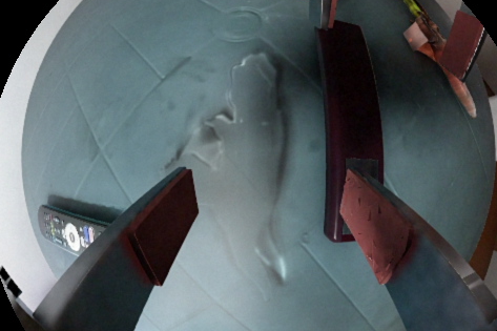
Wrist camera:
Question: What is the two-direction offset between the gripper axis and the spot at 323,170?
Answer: right: 4.4 centimeters and down: 1.4 centimeters

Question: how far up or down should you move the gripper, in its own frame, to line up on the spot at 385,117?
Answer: up: 3.4 centimeters

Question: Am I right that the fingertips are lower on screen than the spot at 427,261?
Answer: no

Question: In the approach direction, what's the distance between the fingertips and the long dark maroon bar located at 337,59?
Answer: 8.1 centimeters

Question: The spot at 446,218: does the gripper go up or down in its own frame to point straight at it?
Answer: down

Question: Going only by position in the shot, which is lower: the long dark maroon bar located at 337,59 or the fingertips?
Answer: the fingertips

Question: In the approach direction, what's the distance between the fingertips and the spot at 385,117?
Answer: 8.4 centimeters

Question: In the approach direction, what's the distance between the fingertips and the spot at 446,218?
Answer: 4.8 centimeters

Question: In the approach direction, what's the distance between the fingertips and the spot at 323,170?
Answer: 6.5 centimeters

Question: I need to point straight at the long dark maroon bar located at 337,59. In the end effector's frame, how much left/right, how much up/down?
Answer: right: 5.6 centimeters and up: 7.7 centimeters

